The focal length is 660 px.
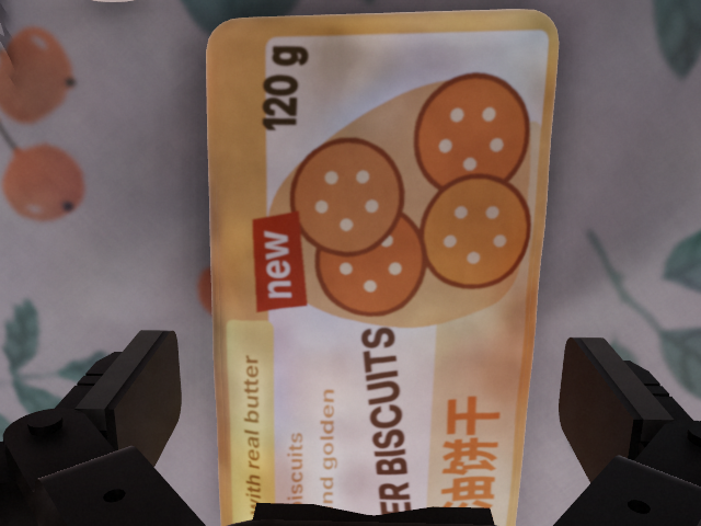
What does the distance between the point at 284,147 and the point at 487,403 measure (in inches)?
3.02

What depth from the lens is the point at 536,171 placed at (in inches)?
5.66

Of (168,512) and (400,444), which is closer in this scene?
(168,512)

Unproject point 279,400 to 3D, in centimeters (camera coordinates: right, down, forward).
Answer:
(-1.7, 3.3, 15.8)

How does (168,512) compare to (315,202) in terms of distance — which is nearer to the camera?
(168,512)

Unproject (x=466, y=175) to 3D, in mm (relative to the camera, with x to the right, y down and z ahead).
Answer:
(25, -19, 143)

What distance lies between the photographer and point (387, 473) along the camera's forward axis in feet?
0.53

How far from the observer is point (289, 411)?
159 millimetres

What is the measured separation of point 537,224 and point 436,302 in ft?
0.09

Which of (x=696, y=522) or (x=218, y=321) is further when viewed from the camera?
(x=218, y=321)

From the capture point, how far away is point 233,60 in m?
0.14

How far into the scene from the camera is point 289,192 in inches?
5.68

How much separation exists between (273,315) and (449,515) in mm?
76

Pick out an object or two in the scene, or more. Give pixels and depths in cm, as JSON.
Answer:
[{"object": "yellow biscuit package", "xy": [387, 406], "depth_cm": 15.7}]

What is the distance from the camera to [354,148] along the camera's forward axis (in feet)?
0.46

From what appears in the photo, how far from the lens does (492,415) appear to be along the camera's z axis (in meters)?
0.16

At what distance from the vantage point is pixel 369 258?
147mm

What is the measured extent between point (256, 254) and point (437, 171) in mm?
44
